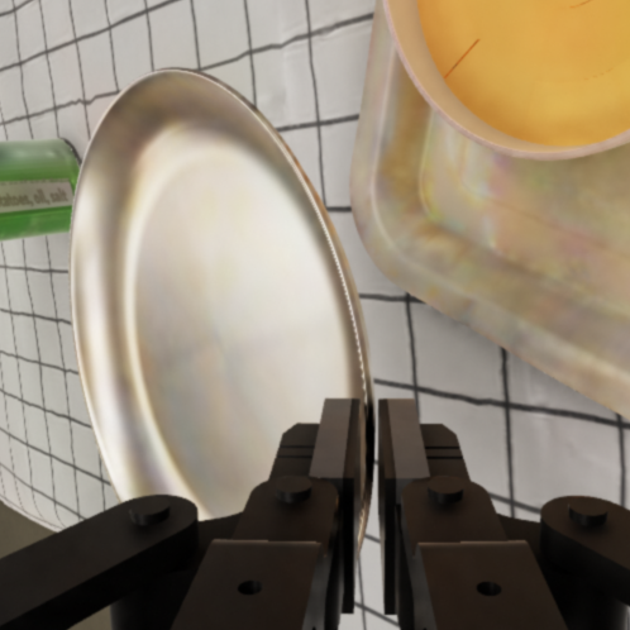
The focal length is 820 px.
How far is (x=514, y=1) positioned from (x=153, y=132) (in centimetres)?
10.4

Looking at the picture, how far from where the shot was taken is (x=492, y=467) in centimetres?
31.7

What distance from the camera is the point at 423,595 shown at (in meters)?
0.087

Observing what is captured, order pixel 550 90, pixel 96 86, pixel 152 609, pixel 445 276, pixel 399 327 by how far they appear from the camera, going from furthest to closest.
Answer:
pixel 96 86 > pixel 399 327 > pixel 445 276 > pixel 550 90 > pixel 152 609

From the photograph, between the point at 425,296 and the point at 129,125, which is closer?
the point at 129,125

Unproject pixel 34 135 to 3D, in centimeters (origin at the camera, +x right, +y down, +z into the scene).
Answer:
(-20.5, -13.2, 60.9)

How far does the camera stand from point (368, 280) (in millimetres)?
352

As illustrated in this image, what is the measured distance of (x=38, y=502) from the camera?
28.78 inches

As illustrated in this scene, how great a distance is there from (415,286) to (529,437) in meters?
0.070

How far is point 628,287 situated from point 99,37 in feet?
1.246

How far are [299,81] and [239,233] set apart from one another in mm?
188

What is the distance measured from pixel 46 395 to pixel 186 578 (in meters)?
0.609

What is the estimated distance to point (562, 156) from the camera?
0.199 m

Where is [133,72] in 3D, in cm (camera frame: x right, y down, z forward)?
(-10.6, -14.3, 48.1)

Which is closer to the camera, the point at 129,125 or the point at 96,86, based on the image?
the point at 129,125

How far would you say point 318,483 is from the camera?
0.116m

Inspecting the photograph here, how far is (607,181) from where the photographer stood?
0.252 metres

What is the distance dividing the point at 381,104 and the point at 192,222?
0.387ft

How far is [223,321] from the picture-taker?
0.691ft

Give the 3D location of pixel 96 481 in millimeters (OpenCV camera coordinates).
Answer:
(-161, 123, 628)

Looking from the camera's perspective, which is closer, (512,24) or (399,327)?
(512,24)

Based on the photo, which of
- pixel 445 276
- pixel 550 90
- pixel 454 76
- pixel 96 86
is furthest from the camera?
pixel 96 86

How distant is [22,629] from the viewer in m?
0.089
